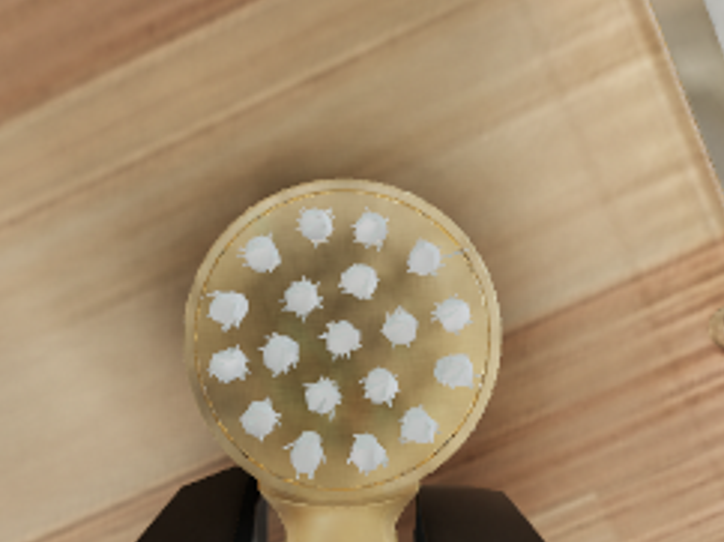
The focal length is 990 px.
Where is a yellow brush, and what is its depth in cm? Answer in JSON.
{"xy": [282, 345], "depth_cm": 10.8}
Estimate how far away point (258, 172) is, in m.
0.142
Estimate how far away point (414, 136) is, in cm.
14.1
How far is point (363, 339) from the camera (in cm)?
12.1
